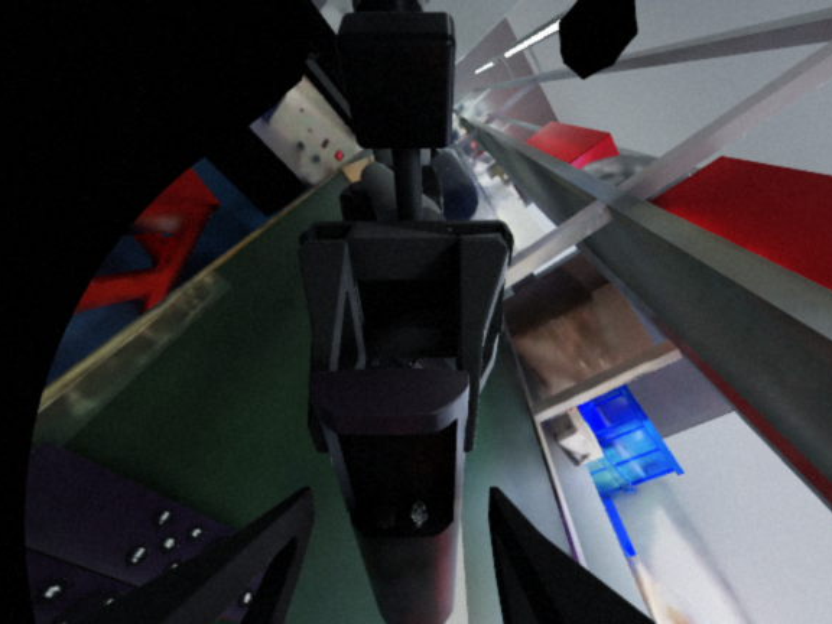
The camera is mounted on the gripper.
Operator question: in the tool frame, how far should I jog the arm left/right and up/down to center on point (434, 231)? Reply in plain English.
Aligning the claw with point (434, 231) in the gripper's frame takes 1.2 centimeters right and 9.5 centimeters up.

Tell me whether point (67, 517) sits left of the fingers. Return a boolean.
True

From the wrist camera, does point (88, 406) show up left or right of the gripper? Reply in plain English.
To reach point (88, 406), the hand has to go left.

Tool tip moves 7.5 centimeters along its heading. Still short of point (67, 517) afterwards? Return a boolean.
False

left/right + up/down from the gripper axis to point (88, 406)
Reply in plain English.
The alignment correction needed for point (88, 406) in the gripper frame is 21.9 centimeters left and 1.8 centimeters down.

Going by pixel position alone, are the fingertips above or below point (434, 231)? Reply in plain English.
In the image, the fingertips are below point (434, 231).

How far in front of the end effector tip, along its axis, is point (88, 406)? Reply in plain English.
Projected onto the approach axis, the distance from the fingertips to point (88, 406) comes to 9.9 centimeters.

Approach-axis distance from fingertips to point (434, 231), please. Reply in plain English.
To be level with point (434, 231), the gripper must still advance 6.0 centimeters.

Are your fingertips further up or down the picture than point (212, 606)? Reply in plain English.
In the picture, the fingertips appear further up.

